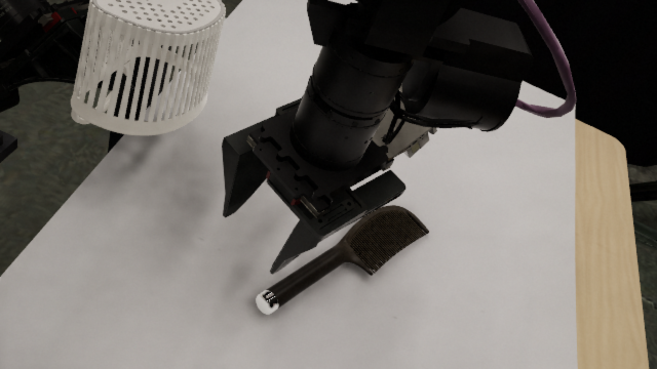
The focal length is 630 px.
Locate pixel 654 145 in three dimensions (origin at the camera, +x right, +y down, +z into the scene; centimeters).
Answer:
(96.3, -11.7, 185.7)

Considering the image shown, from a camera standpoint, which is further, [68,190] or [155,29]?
[68,190]

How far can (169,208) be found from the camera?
57.4 centimetres

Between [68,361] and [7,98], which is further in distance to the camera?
[7,98]

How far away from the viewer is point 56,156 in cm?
136.4

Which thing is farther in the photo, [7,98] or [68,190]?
[68,190]

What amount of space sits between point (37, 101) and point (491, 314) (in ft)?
3.997

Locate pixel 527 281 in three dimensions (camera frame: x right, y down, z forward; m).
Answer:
(0.210, 0.103, 0.664)

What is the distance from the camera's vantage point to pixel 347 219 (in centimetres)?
44.7

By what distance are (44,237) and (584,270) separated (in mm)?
582

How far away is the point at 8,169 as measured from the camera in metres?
1.300

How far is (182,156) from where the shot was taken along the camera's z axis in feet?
2.038

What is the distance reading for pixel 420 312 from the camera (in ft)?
1.934

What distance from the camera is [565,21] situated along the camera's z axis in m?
1.660

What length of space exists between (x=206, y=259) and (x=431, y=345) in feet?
0.708

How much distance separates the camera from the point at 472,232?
2.255 feet

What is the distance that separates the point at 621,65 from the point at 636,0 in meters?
0.188
